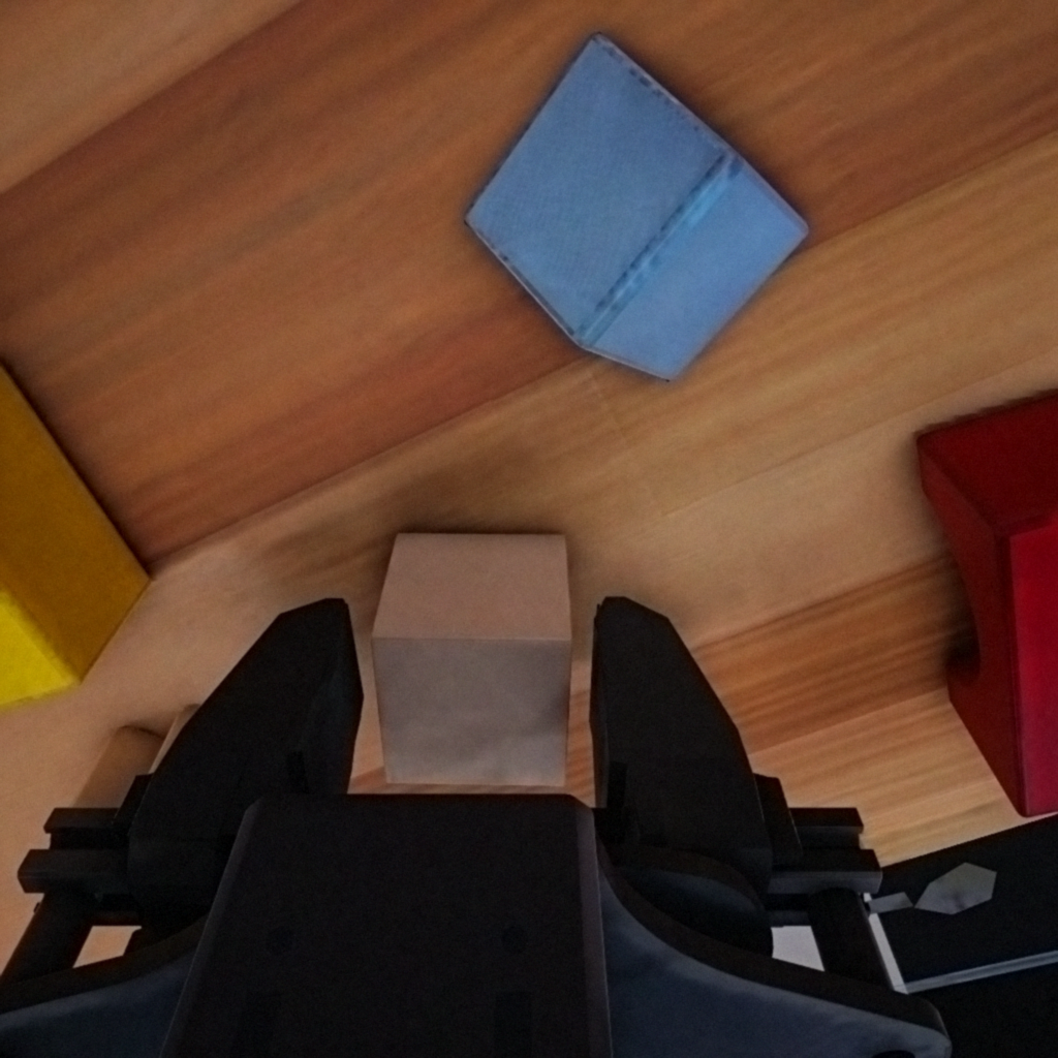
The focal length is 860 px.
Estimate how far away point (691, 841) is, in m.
0.094
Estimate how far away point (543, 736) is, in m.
0.133
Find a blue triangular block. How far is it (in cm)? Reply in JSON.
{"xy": [620, 199], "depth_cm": 10.7}
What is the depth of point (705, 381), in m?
0.134
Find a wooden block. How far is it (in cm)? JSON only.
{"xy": [477, 651], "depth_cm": 12.4}
